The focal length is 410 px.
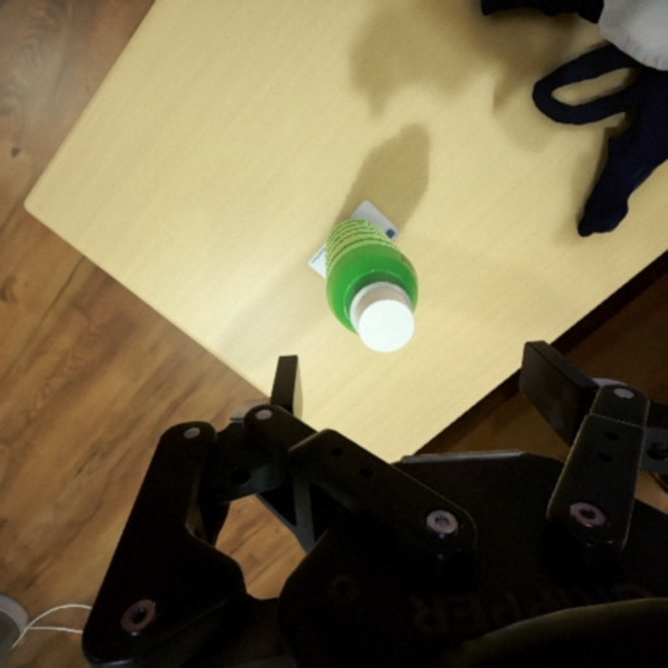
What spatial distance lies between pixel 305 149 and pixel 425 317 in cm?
20.8

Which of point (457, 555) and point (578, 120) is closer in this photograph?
point (457, 555)

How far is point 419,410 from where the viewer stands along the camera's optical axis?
1.598 ft

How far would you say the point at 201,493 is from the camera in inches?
4.35

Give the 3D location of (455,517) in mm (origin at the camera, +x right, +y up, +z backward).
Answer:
(22, -33, -73)

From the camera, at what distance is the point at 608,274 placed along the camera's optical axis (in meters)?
0.430

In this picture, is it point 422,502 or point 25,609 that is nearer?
point 422,502

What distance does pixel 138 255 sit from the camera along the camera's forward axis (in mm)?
409

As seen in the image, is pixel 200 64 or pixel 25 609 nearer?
pixel 200 64

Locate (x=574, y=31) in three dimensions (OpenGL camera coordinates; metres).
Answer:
(0.205, 0.257, -0.348)

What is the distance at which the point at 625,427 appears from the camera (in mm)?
93

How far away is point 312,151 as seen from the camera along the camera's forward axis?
377 millimetres

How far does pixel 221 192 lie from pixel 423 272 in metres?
0.215

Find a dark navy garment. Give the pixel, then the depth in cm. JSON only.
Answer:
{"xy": [650, 121], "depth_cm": 34.3}

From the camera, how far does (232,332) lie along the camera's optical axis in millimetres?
443

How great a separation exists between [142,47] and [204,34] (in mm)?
53

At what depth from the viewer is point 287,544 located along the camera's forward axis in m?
1.171

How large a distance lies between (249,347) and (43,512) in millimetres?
1056
